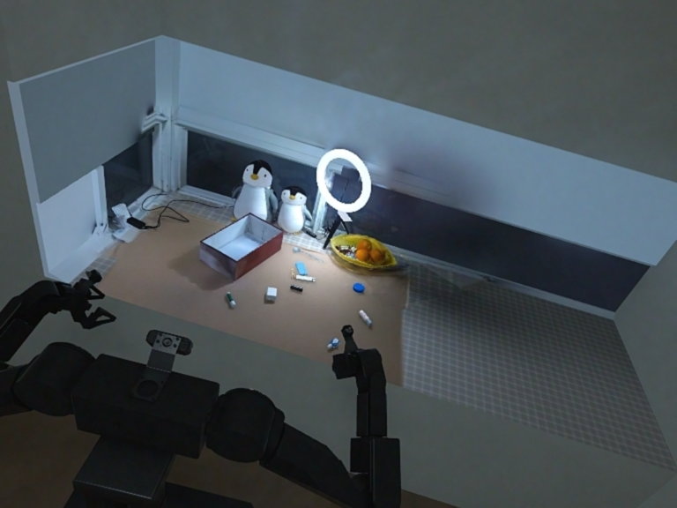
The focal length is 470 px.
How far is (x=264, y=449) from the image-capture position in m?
0.945

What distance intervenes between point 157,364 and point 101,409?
12.9cm

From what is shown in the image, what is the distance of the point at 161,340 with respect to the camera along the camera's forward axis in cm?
99.4

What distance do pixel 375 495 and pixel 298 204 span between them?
4.517 feet

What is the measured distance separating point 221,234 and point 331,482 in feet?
4.007

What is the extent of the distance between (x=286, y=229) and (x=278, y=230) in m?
0.144

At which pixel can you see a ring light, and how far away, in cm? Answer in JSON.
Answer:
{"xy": [335, 204], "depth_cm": 204.2}

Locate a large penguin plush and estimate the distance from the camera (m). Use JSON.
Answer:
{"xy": [259, 194], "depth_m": 2.123}

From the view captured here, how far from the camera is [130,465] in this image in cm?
93.2

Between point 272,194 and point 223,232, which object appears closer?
point 223,232

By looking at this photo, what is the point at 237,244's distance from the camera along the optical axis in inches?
81.23

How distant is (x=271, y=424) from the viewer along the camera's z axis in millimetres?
989

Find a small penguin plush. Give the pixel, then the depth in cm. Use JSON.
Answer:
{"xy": [287, 222], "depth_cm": 217.4}

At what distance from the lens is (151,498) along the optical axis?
89.2 centimetres

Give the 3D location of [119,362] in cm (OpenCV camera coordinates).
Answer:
(-45.8, 22.8, 97.8)

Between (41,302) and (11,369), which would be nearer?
(11,369)

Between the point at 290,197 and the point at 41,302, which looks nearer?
the point at 41,302

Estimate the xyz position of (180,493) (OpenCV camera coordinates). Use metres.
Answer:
(-0.515, 0.779, 1.522)

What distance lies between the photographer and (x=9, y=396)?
965 mm

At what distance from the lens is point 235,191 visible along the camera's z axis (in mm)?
2177
